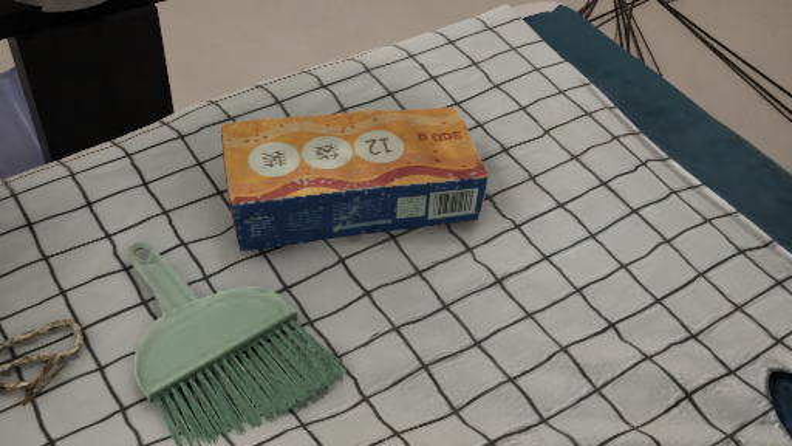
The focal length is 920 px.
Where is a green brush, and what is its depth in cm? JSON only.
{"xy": [218, 339], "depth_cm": 64.2}
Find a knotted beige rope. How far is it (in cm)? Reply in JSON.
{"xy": [40, 356], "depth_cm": 63.5}
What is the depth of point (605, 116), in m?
0.85
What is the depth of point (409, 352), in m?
0.65
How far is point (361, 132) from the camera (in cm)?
74.7
